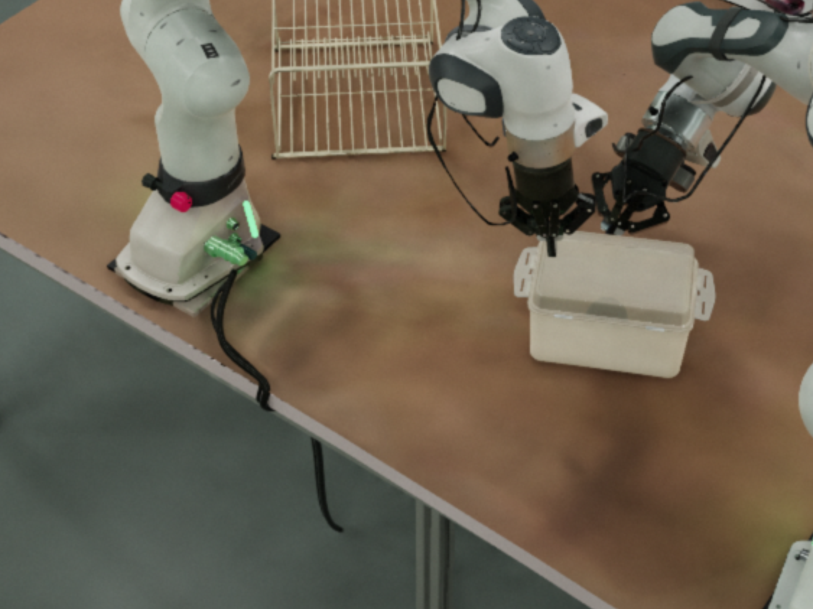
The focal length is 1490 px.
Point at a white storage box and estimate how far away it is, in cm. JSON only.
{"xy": [591, 273], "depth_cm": 198.4}
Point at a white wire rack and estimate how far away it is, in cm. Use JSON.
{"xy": [327, 153], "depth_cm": 235.3}
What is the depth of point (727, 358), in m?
2.053
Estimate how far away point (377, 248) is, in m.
2.211
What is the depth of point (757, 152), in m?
2.360
